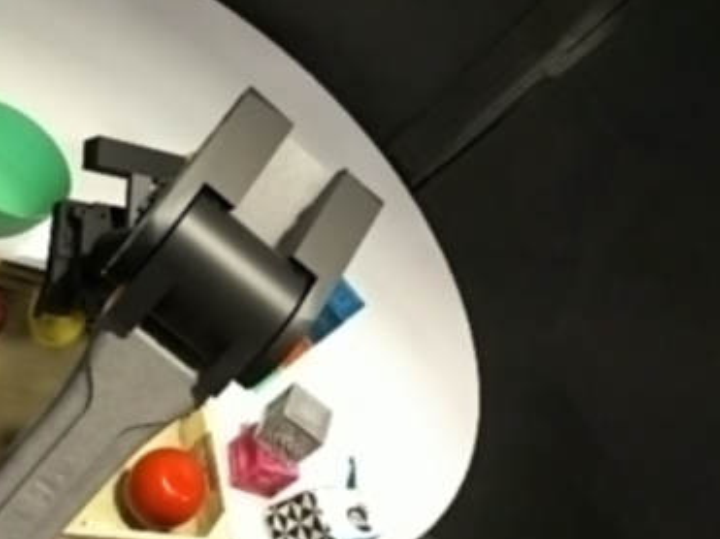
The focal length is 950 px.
The soft toy block at pixel 315,528 is how far from the camera?
=> 37.3 inches
Who is nearer to the camera, the point at 295,340 or the pink block at pixel 274,475?
=> the point at 295,340
Roughly how far is the point at 457,53 from the soft toy block at pixel 315,528 in the actual scene?
=> 37.7 inches
What is the distance between the green bowl at pixel 10,175 and the point at 113,167, measured point to point?
=> 11.2 inches
i need the depth for the green bowl at pixel 10,175
=> 39.7 inches
How far is the grey cube at pixel 292,415 away from the pink block at pixel 274,475?
=> 3.0 inches
Depth estimate for the grey cube at pixel 292,415, please.
=> 37.9 inches
Work out whether the point at 490,417 or the point at 113,167 is the more distant one.
=> the point at 490,417
